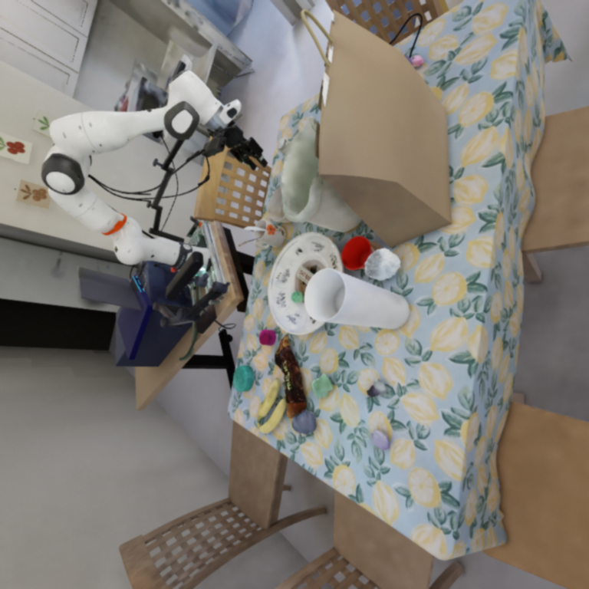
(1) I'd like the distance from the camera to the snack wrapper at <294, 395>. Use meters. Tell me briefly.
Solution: Its depth is about 0.905m.
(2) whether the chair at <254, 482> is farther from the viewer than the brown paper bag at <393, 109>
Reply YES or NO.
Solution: YES
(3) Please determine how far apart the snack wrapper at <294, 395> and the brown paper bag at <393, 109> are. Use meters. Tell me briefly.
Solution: That's roughly 0.794m.
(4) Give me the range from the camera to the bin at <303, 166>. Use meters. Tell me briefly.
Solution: Close to 0.884m.
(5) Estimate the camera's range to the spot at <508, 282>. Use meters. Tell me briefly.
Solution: The camera is 0.703m from the spot at <508, 282>.
